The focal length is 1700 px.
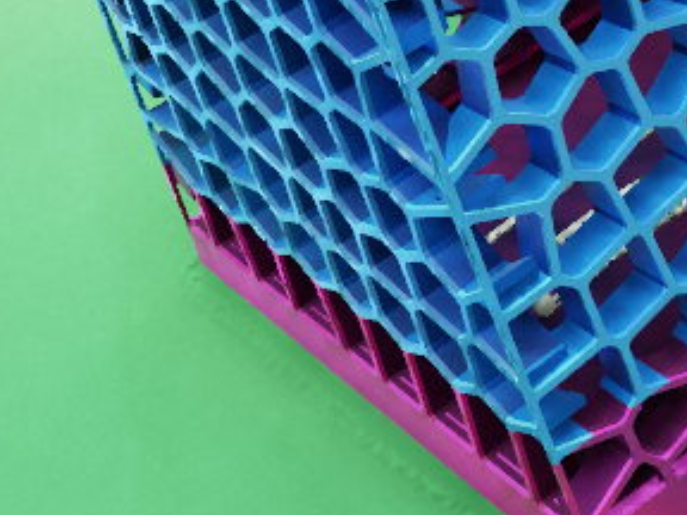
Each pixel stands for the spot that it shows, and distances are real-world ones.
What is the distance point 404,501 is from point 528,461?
0.038 meters

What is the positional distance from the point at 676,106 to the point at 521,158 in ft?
0.341

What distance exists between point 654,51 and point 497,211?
138 millimetres

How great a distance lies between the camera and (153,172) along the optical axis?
0.396 meters

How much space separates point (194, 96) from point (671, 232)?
93 mm

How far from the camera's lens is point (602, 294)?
1.034 ft

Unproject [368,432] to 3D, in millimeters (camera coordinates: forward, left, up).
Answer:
(316, -5, -32)

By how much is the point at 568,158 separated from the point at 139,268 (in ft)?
0.500

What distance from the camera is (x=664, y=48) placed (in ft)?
1.190

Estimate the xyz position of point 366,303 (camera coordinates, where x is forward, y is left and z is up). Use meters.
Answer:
(0.296, -0.004, -0.008)

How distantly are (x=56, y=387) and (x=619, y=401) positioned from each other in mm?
134

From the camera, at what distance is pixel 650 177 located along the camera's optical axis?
258 mm

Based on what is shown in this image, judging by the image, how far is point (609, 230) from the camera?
252 mm

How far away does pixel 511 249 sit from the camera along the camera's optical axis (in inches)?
13.08

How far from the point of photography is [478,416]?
0.280 meters

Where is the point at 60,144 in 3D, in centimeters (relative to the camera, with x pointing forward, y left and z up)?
(41.6, 6.7, 2.7)

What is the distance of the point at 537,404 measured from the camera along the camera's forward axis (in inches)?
9.93

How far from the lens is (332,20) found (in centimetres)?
24.1
